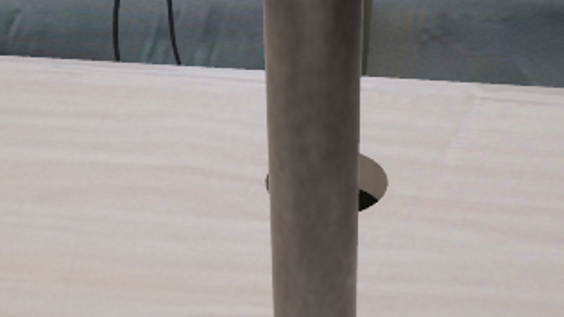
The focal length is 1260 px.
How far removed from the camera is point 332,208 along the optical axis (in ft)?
0.775

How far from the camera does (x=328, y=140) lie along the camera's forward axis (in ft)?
0.746

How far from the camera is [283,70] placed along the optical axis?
0.221 m

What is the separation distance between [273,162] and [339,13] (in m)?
0.035

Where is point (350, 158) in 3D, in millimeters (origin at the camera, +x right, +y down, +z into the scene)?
(13, 0, 233)

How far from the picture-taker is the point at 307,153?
22.8 centimetres

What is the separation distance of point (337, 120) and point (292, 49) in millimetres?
17

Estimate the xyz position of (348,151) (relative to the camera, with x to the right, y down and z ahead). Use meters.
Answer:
(0.012, -0.001, 0.231)

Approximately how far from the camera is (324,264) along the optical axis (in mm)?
243

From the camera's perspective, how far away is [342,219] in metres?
0.239

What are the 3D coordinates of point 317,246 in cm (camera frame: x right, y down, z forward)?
(0.7, 1.7, 24.0)

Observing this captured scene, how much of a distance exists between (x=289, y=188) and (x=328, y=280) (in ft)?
0.074

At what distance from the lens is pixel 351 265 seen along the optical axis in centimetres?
24.8

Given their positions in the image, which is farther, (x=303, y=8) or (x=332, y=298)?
(x=332, y=298)

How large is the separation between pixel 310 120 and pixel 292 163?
0.034ft

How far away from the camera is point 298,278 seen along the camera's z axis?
0.806 ft

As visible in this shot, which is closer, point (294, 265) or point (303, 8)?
point (303, 8)

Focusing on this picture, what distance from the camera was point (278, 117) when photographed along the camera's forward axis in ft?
0.746
